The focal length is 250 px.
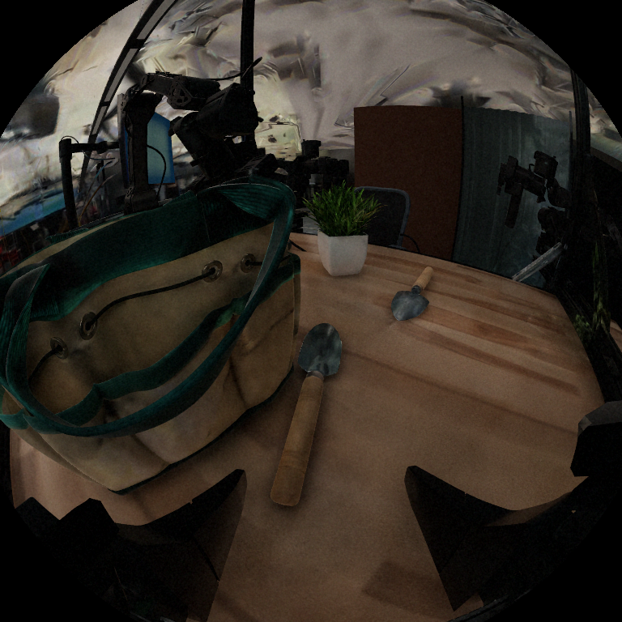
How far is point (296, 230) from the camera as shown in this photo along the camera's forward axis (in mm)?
895

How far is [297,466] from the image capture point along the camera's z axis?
11.8 cm

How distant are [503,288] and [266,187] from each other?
451mm

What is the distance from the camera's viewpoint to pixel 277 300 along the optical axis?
13.3cm

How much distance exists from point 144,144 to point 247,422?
1.947 ft

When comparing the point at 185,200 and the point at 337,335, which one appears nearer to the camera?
the point at 185,200

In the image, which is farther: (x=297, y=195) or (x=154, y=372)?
(x=297, y=195)

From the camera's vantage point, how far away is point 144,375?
7.5 centimetres

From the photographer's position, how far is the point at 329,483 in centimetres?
12.1

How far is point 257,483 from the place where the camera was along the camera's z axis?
12.1cm

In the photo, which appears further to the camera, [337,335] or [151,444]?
[337,335]

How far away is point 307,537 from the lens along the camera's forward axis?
0.300 feet

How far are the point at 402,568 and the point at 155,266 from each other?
0.18 meters

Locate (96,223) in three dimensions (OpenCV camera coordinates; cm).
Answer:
(-77.9, -32.0, 61.0)

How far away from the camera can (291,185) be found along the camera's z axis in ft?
2.78

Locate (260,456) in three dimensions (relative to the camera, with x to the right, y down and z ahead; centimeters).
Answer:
(-3.3, 9.4, 13.8)

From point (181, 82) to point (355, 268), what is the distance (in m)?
0.41
